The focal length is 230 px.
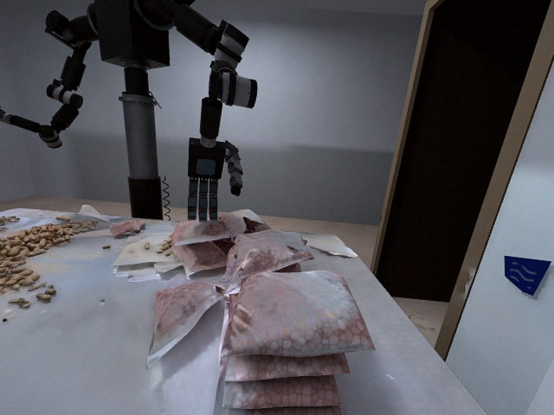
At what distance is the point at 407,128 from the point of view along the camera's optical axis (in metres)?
1.52

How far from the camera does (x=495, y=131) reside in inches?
60.91

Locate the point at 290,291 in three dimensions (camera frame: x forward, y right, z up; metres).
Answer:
(0.389, 0.023, -0.142)

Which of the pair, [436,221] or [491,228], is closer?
[491,228]

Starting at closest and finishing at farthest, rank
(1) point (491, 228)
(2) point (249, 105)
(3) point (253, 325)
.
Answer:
1. (3) point (253, 325)
2. (2) point (249, 105)
3. (1) point (491, 228)

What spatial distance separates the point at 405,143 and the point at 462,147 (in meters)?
0.39

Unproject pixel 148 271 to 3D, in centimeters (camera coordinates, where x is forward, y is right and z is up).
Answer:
(66.7, -37.0, -18.6)

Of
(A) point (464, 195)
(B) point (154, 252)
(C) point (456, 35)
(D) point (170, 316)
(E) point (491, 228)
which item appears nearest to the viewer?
(D) point (170, 316)

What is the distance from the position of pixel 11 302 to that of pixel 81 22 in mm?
1323

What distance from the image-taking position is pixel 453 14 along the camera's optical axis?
1.39 metres

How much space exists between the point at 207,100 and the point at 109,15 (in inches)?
35.89

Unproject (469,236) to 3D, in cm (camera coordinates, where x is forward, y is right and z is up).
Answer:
(175.1, 145.6, -21.9)

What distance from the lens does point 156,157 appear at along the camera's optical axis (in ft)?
4.06

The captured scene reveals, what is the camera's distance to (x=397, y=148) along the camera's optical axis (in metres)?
1.58

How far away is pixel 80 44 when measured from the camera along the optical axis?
1.23 m

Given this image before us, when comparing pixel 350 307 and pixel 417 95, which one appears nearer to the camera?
pixel 350 307

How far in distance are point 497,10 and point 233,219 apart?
1973 mm

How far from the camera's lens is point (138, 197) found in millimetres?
1212

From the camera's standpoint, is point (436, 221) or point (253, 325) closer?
point (253, 325)

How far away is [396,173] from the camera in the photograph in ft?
5.24

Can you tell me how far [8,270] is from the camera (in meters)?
0.61

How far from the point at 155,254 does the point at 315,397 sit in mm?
623

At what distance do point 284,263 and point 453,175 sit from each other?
1682 millimetres
